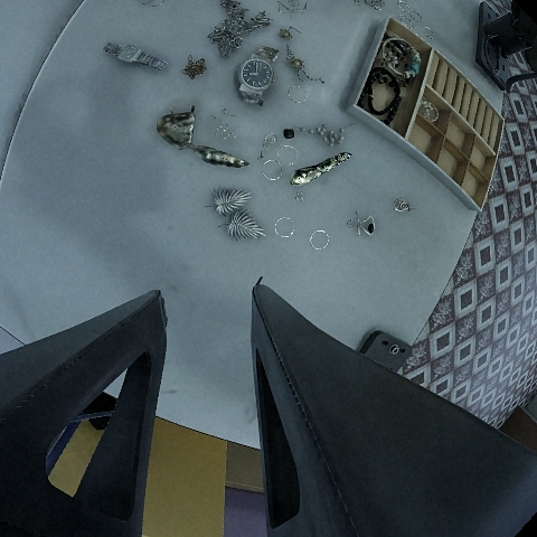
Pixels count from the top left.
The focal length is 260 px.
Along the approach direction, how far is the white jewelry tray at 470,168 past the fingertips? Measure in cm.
Around 19.2 centimetres
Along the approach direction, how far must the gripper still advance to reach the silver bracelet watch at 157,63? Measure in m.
Around 0.216 metres
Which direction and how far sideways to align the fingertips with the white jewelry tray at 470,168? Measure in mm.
Right by 294 millimetres
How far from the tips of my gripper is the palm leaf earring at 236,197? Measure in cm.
Around 18.5 centimetres
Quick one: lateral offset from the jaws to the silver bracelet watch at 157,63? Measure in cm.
Left by 7.4 centimetres
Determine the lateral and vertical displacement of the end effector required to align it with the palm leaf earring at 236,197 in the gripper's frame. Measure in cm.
Right by 0.6 centimetres / down by 1.5 centimetres
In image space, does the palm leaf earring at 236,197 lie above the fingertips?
Yes
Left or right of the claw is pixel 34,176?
Left
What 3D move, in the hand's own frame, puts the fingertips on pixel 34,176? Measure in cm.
Left by 23.7 centimetres / up by 2.7 centimetres / forward by 19.9 centimetres
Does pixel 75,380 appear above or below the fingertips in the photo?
Below
